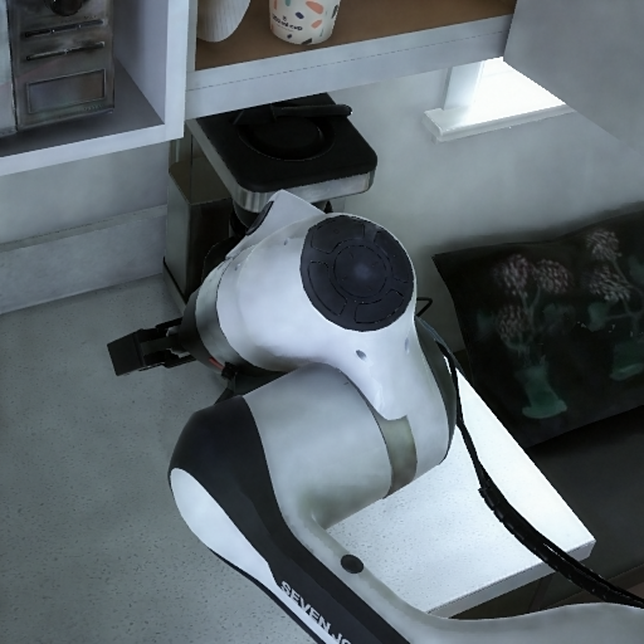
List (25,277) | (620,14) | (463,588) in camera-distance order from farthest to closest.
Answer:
(25,277) → (463,588) → (620,14)

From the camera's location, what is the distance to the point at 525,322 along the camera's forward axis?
1.95 meters

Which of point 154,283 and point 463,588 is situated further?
point 154,283

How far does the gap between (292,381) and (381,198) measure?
1.15m

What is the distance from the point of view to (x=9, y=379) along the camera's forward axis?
4.928 ft

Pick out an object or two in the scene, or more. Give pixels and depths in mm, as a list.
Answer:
- black coffee scoop [271,111]: 1367 mm

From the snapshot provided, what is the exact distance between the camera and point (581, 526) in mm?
1433

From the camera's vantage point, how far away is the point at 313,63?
1118 millimetres

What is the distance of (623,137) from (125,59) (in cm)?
47.9

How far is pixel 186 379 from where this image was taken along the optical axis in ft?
5.04

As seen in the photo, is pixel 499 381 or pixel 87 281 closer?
pixel 87 281

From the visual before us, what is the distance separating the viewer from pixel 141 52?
1.06m

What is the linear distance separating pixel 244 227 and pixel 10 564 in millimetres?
489

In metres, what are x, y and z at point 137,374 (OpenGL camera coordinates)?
(-0.238, -0.068, -1.533)

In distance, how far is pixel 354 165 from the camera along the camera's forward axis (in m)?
1.34

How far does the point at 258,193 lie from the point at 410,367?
0.63m

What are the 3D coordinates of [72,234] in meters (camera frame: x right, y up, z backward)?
(-0.328, 0.115, -1.558)

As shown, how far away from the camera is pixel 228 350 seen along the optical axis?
78.6cm
